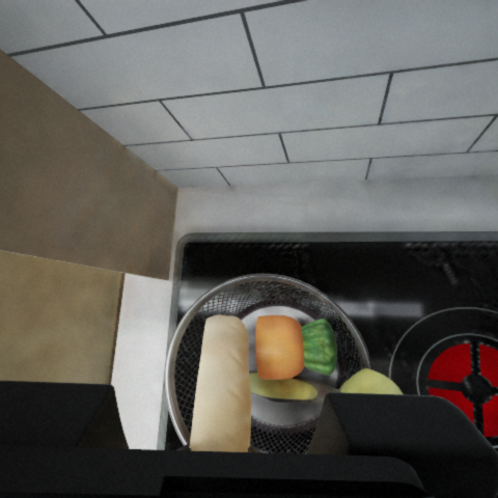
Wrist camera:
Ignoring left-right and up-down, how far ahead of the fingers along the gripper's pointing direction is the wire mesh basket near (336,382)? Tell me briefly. 0.060 m.
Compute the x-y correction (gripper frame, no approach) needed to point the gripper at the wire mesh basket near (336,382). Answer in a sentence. Shift 0.070 m to the right and 0.014 m down.
